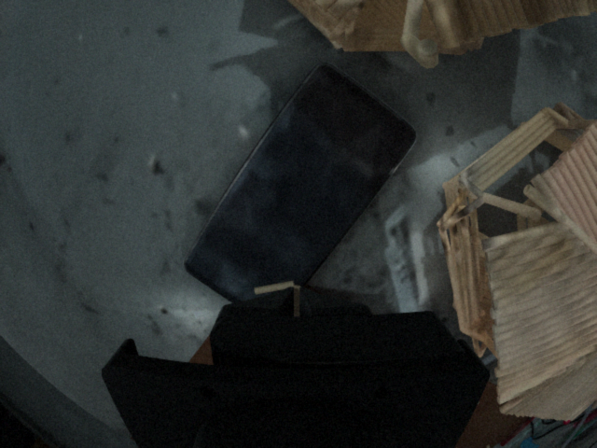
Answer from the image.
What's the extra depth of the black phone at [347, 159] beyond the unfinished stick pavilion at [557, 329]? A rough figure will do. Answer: 8 cm
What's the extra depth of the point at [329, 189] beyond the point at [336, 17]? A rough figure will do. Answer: 11 cm
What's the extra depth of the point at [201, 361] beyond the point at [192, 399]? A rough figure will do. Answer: 17 cm
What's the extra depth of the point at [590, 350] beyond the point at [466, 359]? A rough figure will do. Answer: 3 cm
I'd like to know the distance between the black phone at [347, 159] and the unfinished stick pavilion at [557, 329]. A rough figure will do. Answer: 15 cm
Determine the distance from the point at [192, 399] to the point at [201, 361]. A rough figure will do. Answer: 19 cm
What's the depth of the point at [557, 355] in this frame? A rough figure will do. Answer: 10 cm
